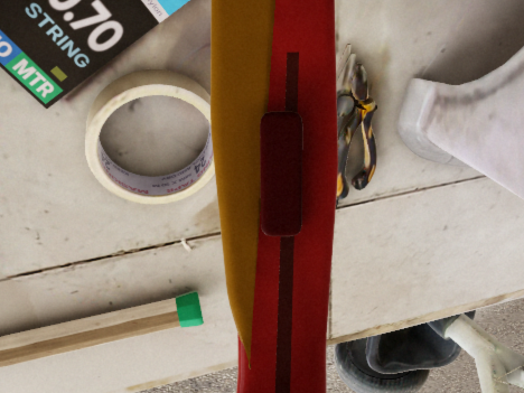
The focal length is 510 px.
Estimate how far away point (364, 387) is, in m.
0.95
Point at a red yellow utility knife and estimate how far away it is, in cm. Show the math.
Location: (293, 45)
Opposite edges: (219, 216), (334, 216)
Apparent size = 334 - 219 = 115 px
True size ≈ 2.5 cm
Depth = focal length * true size / apparent size = 510 * 2.5 / 115 = 11.1 cm
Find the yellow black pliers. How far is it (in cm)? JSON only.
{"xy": [368, 111], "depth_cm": 37.5}
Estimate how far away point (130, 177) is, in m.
0.37
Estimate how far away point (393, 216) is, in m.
0.46
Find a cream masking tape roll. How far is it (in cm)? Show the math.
Location: (179, 181)
Opposite edges: (150, 69), (150, 203)
Apparent size = 203 - 69 = 134 px
True size ≈ 9.4 cm
Depth = focal length * true size / apparent size = 510 * 9.4 / 134 = 35.8 cm
